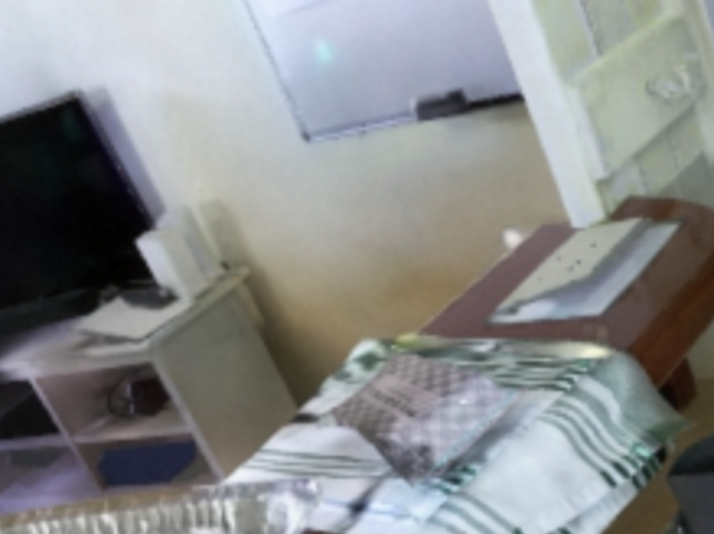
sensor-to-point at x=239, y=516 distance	76.8 centimetres
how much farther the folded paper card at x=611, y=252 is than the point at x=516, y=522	33.8 centimetres
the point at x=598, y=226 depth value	114.7 centimetres
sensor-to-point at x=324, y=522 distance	82.1 centimetres
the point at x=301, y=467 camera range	90.9 centimetres
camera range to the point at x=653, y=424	82.5 centimetres
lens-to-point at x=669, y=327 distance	91.2 centimetres
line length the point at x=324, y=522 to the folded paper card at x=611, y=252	40.2 centimetres
